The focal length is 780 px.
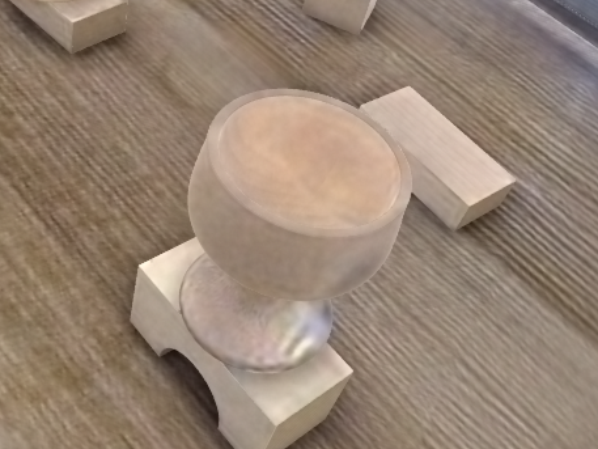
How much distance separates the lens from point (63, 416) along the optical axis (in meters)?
0.215

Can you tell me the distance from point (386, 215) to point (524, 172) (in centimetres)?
18.5

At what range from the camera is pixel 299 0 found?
0.383 m

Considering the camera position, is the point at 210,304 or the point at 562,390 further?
the point at 562,390

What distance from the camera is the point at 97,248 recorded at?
257 millimetres

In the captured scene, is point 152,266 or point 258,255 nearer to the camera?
point 258,255

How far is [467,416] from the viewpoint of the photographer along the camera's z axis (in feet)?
0.819

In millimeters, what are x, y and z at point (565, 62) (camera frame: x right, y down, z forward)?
(131, -80, 403)

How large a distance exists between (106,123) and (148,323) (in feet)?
0.324

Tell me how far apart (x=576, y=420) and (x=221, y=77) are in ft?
0.622

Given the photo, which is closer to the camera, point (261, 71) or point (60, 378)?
point (60, 378)

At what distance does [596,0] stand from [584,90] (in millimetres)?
73

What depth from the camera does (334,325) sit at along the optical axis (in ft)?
0.854

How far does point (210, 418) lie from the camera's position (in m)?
0.226

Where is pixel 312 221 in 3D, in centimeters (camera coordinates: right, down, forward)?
(0.3, 0.0, 19.5)

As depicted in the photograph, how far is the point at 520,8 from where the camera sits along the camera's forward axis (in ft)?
1.403

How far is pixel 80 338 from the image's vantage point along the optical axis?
233mm
